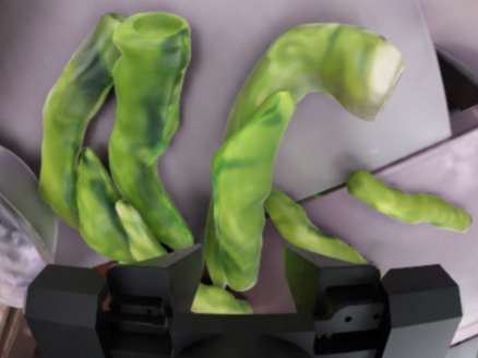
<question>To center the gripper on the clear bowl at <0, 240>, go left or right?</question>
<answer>left</answer>
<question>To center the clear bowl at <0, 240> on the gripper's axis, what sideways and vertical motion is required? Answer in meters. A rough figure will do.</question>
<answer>0.26 meters left; 0.05 meters down</answer>
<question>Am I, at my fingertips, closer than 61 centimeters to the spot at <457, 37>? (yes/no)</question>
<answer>yes</answer>
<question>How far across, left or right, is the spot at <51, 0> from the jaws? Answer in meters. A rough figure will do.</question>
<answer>0.12 meters left</answer>
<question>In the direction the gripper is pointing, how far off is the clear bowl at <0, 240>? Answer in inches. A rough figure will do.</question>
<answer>about 3 inches</answer>
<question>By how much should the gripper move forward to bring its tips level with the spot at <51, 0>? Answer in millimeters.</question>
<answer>about 12 millimeters</answer>
